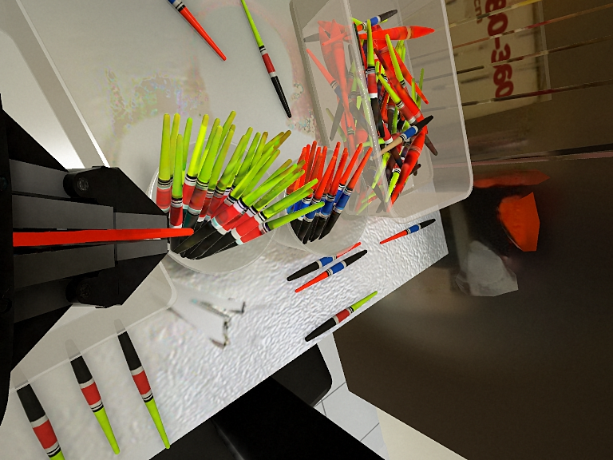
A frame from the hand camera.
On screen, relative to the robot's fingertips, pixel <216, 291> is lower.
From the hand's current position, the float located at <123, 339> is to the left.
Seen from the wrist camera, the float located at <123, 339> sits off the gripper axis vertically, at 88 mm down.
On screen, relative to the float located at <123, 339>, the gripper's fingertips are higher.
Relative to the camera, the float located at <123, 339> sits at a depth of 271 mm.
